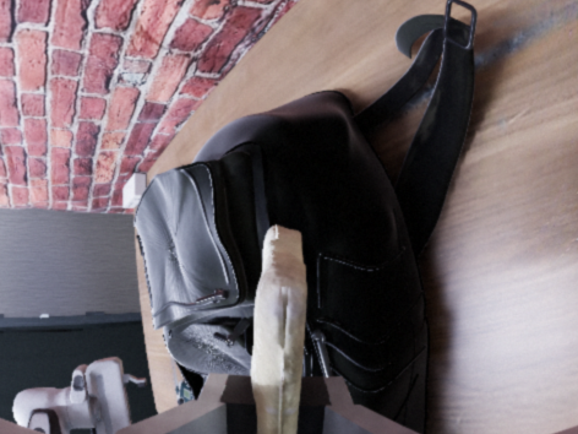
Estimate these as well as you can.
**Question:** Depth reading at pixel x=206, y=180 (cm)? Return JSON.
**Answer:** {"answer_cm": 26.8}

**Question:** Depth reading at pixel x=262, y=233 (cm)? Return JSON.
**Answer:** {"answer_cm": 26.9}

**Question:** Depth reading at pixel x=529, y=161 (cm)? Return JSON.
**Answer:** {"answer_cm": 25.0}

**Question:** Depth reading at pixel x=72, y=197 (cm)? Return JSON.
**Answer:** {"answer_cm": 100.8}

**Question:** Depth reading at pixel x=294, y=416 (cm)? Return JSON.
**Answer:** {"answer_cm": 6.1}

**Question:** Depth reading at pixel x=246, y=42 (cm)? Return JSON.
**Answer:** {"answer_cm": 60.1}

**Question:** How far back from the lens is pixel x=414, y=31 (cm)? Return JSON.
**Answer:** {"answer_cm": 27.9}

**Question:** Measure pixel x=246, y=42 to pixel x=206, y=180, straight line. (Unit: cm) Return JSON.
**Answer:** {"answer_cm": 44.7}

